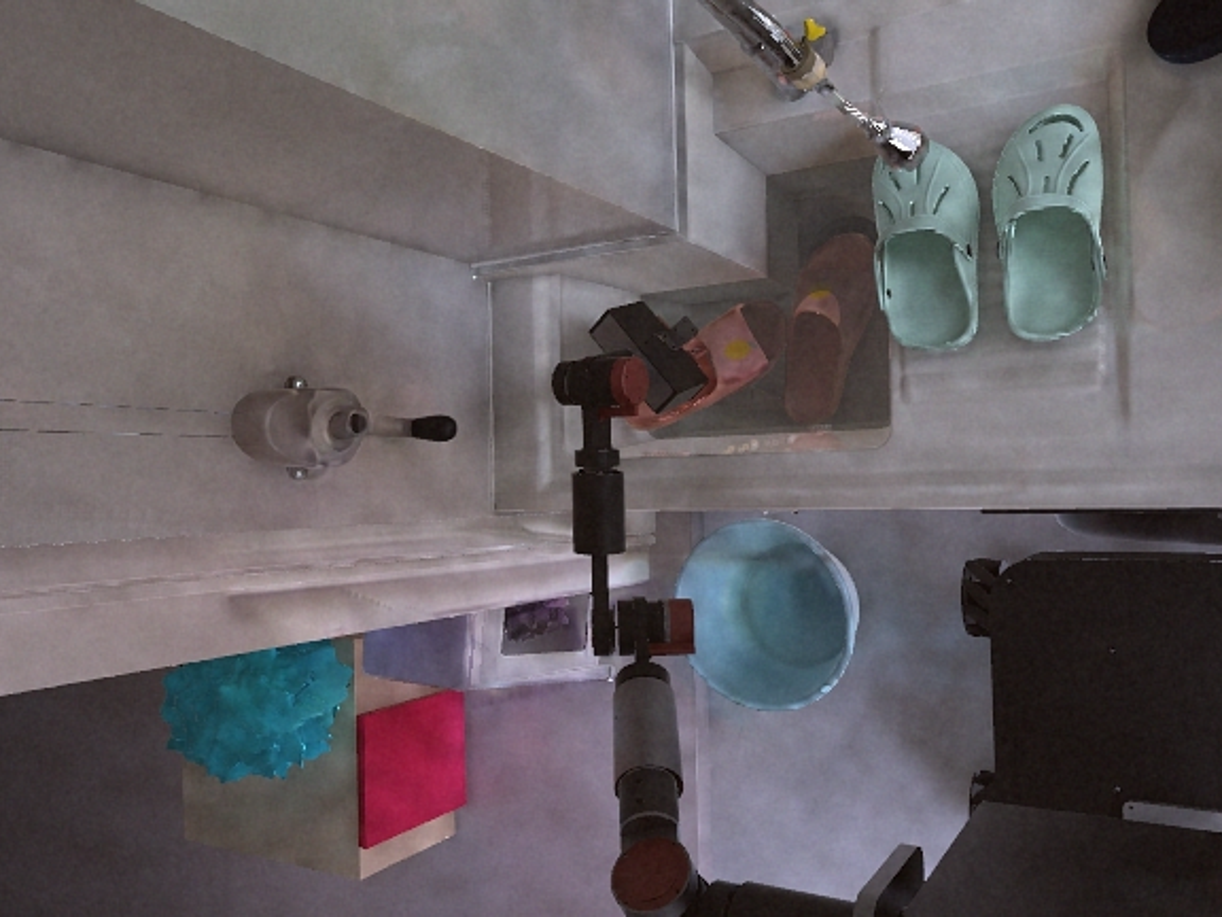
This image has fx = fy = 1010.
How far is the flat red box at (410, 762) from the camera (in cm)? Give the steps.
Physical span ~ 30.1 cm
Edge pixels: (409, 700), (412, 827)
Span in the image = sqrt((412 - 409)**2 + (827 - 700)**2) = 127 px
Depth = focal length * physical span / span in the image = 1010 * 30.1 / 127 = 239.4 cm
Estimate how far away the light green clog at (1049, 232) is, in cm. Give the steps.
Physical span ~ 23.4 cm
Edge pixels: (1044, 108), (1054, 339)
Span in the image = sqrt((1054 - 1044)**2 + (339 - 108)**2) = 231 px
Depth = focal length * physical span / span in the image = 1010 * 23.4 / 231 = 102.3 cm
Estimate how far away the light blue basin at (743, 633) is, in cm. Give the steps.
Physical span ~ 38.6 cm
Edge pixels: (679, 572), (850, 657)
Span in the image = sqrt((850 - 679)**2 + (657 - 572)**2) = 191 px
Depth = focal length * physical span / span in the image = 1010 * 38.6 / 191 = 204.1 cm
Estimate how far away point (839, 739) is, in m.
2.148
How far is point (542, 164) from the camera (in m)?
0.974
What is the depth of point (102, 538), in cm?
90.3
